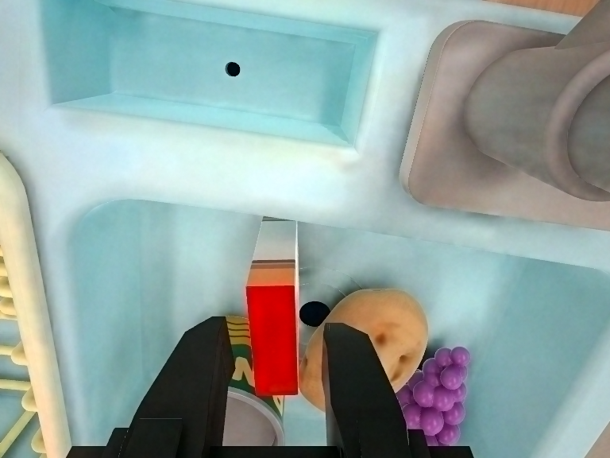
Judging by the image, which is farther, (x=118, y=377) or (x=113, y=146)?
(x=118, y=377)

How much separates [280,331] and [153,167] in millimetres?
67

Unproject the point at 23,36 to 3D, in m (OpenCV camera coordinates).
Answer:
(-0.077, -0.053, 0.101)

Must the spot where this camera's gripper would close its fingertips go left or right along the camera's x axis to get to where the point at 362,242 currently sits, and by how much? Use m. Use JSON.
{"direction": "right", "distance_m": 0.040}

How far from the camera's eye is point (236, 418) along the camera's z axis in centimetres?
17.6

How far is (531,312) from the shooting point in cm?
18.6

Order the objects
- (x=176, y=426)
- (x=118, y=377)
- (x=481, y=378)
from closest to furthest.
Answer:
1. (x=176, y=426)
2. (x=118, y=377)
3. (x=481, y=378)

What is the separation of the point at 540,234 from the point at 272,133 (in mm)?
97

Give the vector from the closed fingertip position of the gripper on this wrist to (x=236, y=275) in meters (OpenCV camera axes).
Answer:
(-0.027, -0.013, 0.072)

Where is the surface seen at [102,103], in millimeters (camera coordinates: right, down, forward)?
(-66, -41, 121)

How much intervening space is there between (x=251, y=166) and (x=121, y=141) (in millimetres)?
40

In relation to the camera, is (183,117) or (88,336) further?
(88,336)

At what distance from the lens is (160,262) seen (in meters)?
0.196

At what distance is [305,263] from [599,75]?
15.0 centimetres

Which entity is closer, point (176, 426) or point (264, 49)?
point (176, 426)

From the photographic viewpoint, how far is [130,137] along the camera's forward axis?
112mm

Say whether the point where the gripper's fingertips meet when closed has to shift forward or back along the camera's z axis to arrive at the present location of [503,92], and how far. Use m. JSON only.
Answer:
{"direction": "back", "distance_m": 0.045}

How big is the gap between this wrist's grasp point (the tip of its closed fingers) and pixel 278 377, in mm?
16

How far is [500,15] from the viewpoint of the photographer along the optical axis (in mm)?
100

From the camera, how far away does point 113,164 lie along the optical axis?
0.116 metres

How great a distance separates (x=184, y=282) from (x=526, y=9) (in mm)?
184

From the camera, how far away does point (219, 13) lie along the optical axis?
0.110m

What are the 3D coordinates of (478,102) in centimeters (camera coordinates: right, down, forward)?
(4.4, -3.2, 9.3)

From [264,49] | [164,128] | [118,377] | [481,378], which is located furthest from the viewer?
[481,378]

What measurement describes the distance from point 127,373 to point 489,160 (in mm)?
201

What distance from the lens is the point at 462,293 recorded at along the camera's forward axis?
0.205 m

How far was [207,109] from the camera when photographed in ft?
0.452
